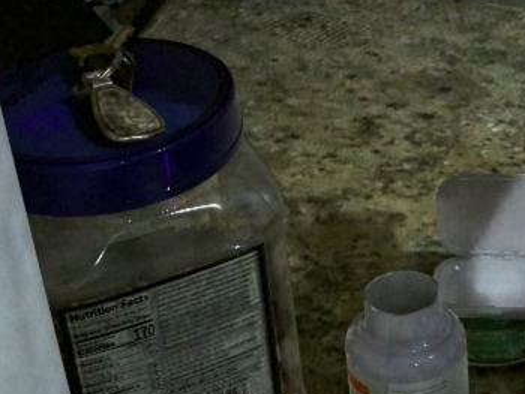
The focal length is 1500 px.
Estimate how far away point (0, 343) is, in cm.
46.2
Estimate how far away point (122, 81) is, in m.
0.606
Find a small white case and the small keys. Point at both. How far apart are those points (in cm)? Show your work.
Small white case: at (497, 226), depth ~ 75.0 cm
Small keys: at (120, 117), depth ~ 58.2 cm
Offset across the image ~ 16.5 cm
Depth offset = 75.0 - 58.2 = 16.8 cm
Distance = sqrt(offset across the image**2 + depth offset**2) = sqrt(16.5**2 + 16.8**2) = 23.5 cm
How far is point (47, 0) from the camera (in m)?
1.082
